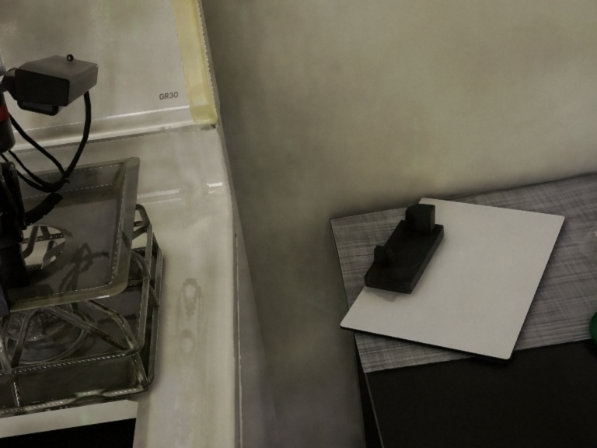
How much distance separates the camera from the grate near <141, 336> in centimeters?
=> About 74.9 centimetres.
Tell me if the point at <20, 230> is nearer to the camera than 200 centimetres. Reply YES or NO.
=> YES.
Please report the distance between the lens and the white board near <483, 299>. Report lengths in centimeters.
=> About 105.0 centimetres.
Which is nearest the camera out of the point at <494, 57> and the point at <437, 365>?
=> The point at <437, 365>.
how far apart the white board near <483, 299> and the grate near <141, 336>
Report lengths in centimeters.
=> About 46.3 centimetres.
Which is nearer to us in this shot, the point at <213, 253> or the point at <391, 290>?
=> The point at <213, 253>.
